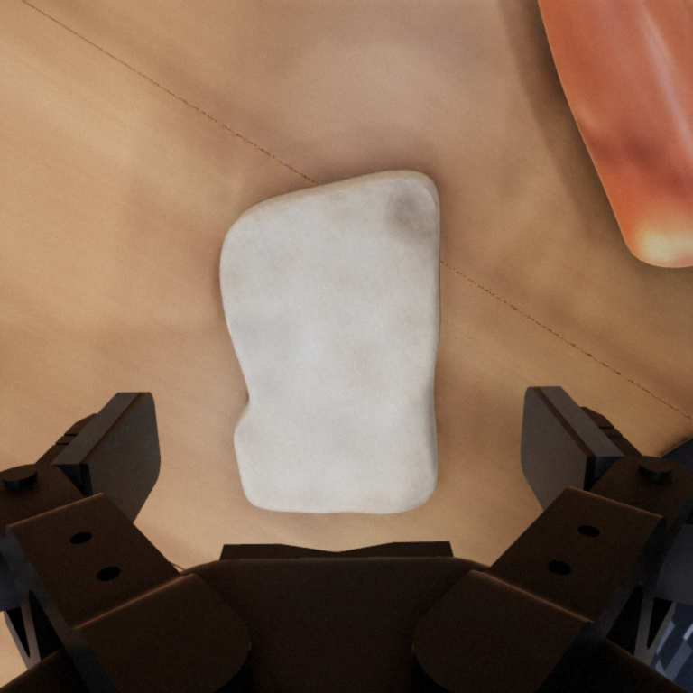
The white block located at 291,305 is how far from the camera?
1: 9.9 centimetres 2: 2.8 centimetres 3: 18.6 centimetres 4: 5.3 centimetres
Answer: 3
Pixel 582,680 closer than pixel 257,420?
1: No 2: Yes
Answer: 2
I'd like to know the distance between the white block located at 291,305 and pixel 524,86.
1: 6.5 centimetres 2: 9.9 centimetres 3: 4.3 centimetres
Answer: 2
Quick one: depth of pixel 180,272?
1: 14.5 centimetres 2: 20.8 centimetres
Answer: 2
